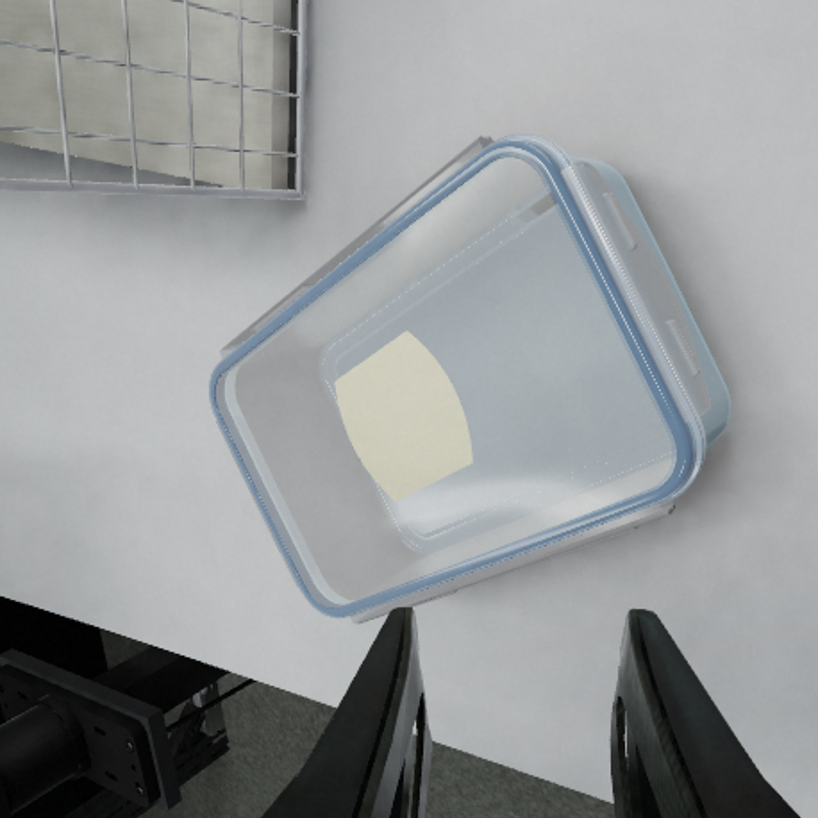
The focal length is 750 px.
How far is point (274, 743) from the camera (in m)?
1.62
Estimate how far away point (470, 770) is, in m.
1.32
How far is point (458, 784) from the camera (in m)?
1.35
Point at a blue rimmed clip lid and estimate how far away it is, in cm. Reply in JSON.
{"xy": [404, 386], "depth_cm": 26.3}
